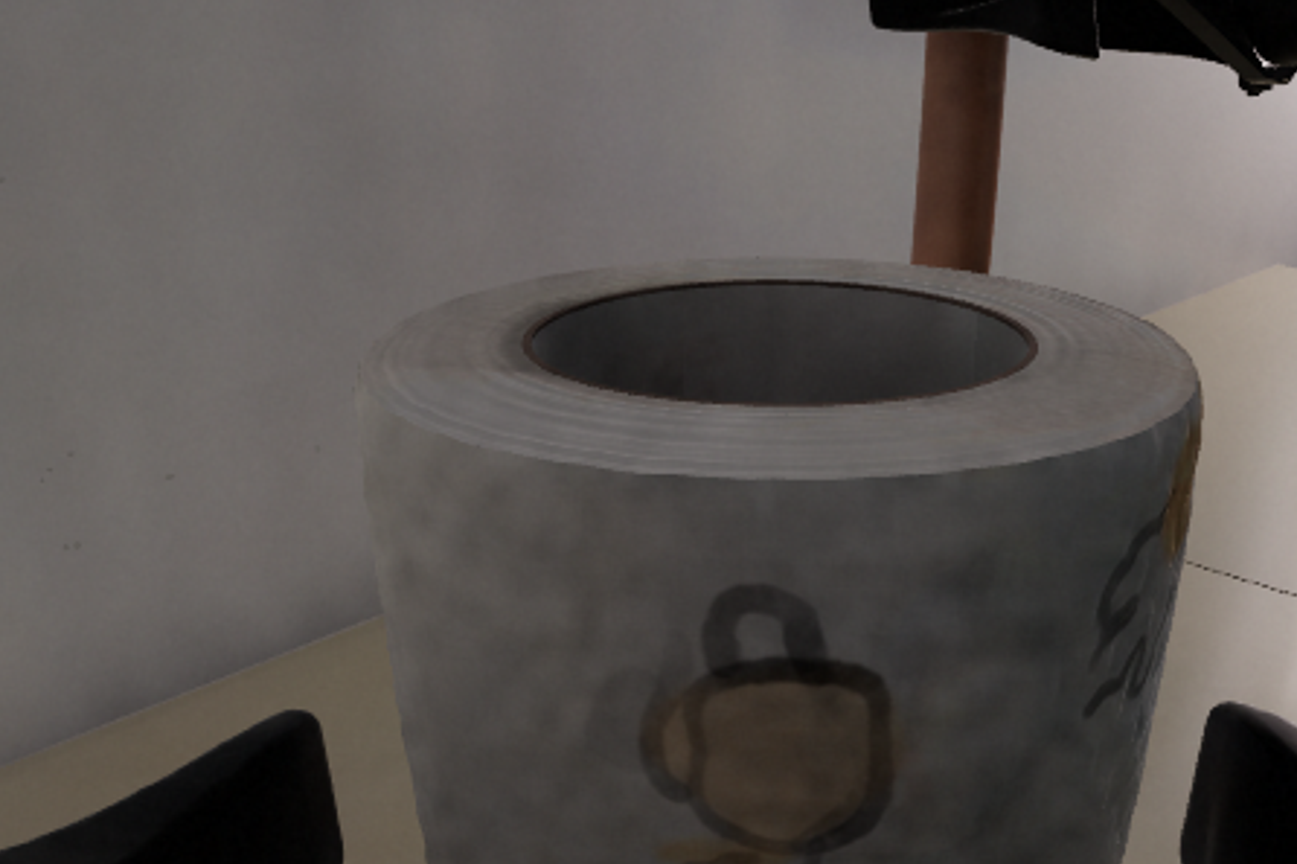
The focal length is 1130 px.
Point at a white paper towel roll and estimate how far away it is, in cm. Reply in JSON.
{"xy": [902, 594], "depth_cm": 7.4}
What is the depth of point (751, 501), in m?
0.072
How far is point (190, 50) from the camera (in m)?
0.402
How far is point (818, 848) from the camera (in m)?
0.082
